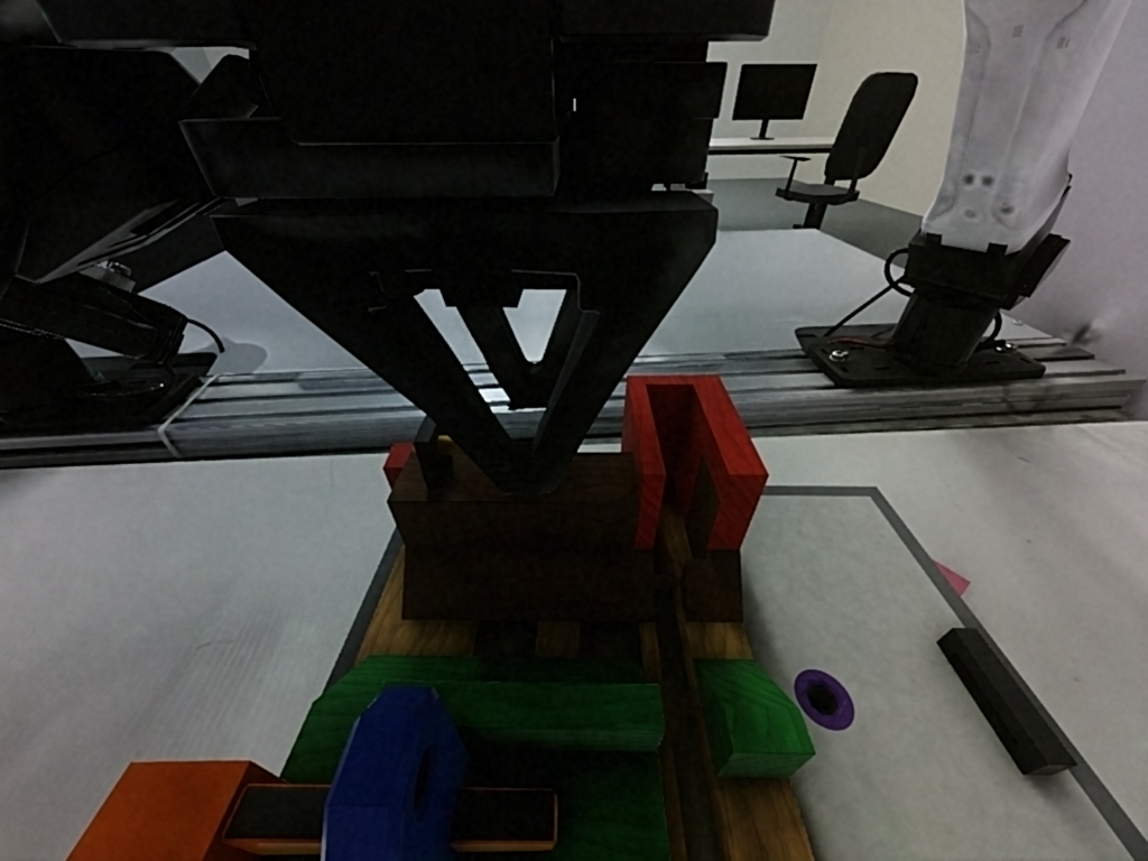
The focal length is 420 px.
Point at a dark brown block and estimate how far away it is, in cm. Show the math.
Position in the image: (611, 531)
Edge pixels: (387, 498), (759, 498)
Span in pixels = 759 - 387 = 372 px
Real span ~ 11.4 cm
Depth = focal length * real span / span in pixels = 420 * 11.4 / 372 = 12.9 cm
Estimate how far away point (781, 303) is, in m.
0.544
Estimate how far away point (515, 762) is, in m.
0.093
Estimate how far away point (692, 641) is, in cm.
13.3
